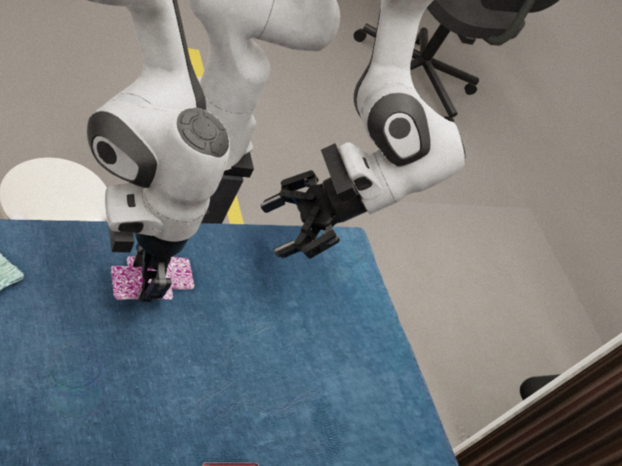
What's the distance to point [252, 263] from the camera position?
Options: 64.6cm | 90.6cm | 127.0cm
Answer: 127.0cm
Point [270, 385] vs point [143, 236], which is nearer the lens?
Options: point [270, 385] | point [143, 236]
Answer: point [143, 236]
Is point [347, 407] less than 60cm away from where the picture was taken?
Options: Yes | No
Answer: No
Report the depth value at point [346, 423].
Options: 65.8cm | 114.5cm | 199.2cm
Answer: 114.5cm
